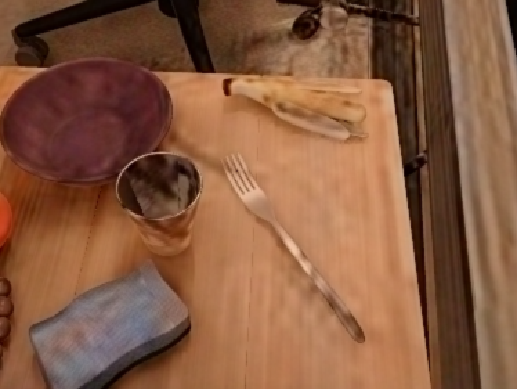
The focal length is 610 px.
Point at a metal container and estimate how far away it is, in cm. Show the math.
Position in the image: (166, 180)
Opposite edges: (140, 156), (192, 238)
Apparent span = sqrt((192 - 140)**2 + (238 - 156)**2) = 97 px
Physical span ~ 8.4 cm
Distance = focal length * physical span / apparent span = 610 * 8.4 / 97 = 52.8 cm
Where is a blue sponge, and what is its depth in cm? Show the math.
Position in the image: (112, 346)
Opposite edges: (41, 376), (173, 291)
Apparent span = sqrt((173 - 41)**2 + (376 - 291)**2) = 157 px
Physical span ~ 11.6 cm
Distance = focal length * physical span / apparent span = 610 * 11.6 / 157 = 45.1 cm
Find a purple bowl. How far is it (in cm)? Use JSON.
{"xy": [62, 141], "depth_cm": 62.3}
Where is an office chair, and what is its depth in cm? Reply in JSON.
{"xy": [26, 38], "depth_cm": 131.1}
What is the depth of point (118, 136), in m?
0.627
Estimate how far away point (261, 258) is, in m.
0.546
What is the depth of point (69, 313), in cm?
48.1
